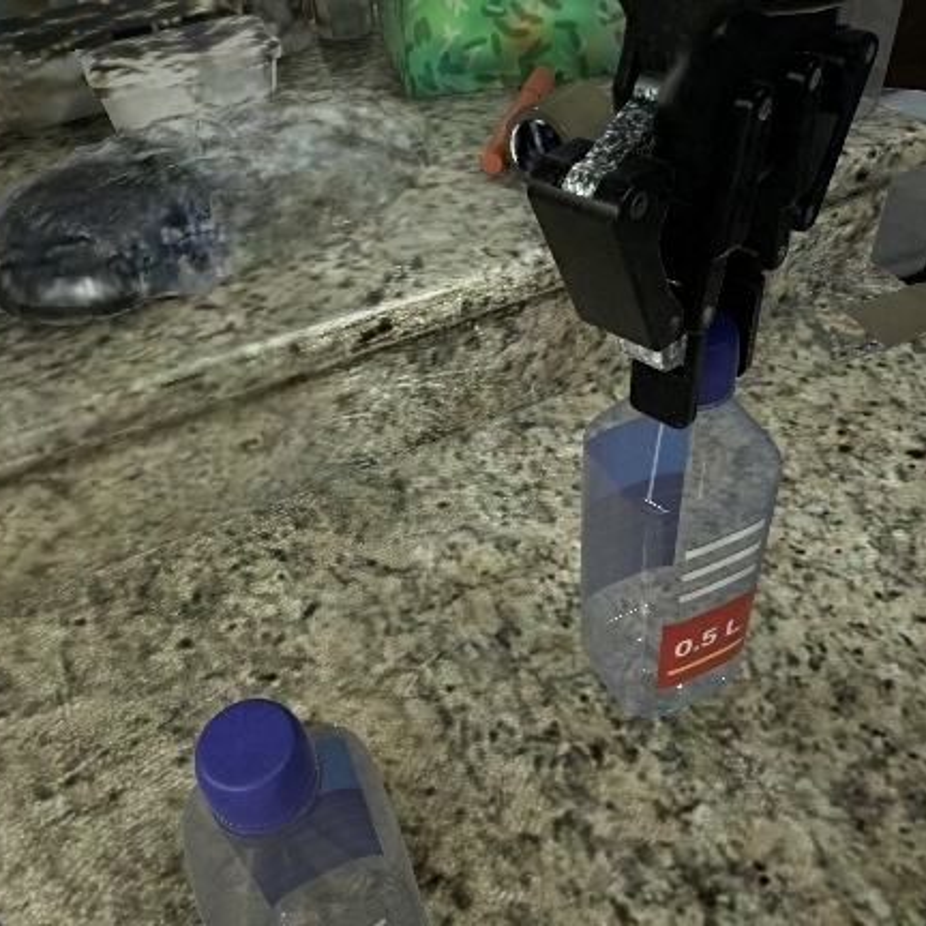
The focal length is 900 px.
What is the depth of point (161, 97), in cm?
61.5
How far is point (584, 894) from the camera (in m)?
0.375
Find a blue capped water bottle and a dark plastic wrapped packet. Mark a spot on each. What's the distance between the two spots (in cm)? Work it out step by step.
Blue capped water bottle: at (680, 626), depth ≈ 34.1 cm
Dark plastic wrapped packet: at (76, 241), depth ≈ 49.5 cm
Difference in the image plane ≈ 35.2 cm
Depth difference = 49.5 - 34.1 = 15.4 cm
Total distance = √(difference in the image plane² + depth difference²) = √(35.2² + 15.4²) = 38.4 cm
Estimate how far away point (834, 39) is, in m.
0.259
